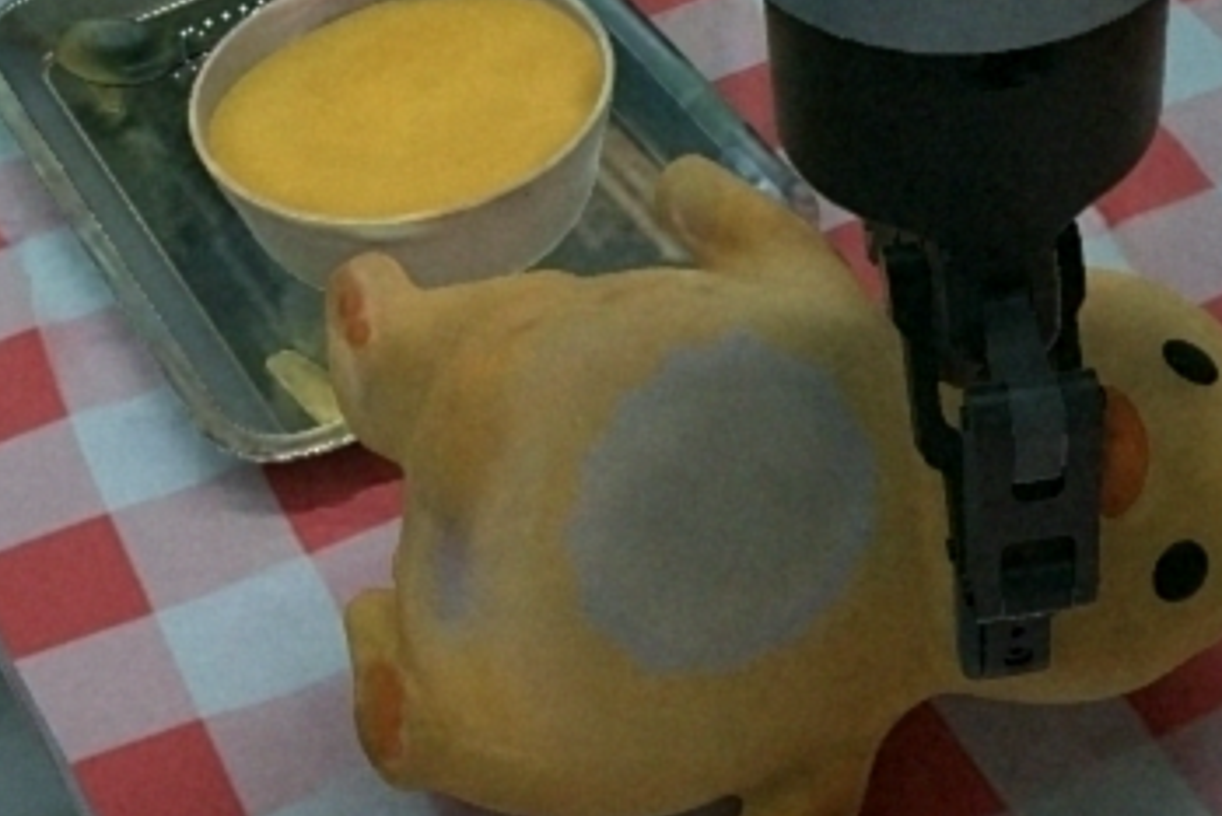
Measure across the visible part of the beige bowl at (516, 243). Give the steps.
Real size ≈ 11.6 cm
Edge pixels: (189, 124), (604, 124)
Apparent size = 604 − 189 = 415 px
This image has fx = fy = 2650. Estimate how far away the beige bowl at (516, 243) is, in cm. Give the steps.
Distance from the camera = focal length × real size / apparent size = 2650 × 11.6 / 415 = 74.1 cm
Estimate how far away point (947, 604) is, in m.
0.567
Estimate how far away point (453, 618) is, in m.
0.553
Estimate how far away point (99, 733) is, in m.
0.661
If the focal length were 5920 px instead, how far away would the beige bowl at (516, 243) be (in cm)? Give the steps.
Distance from the camera = focal length × real size / apparent size = 5920 × 11.6 / 415 = 165.5 cm
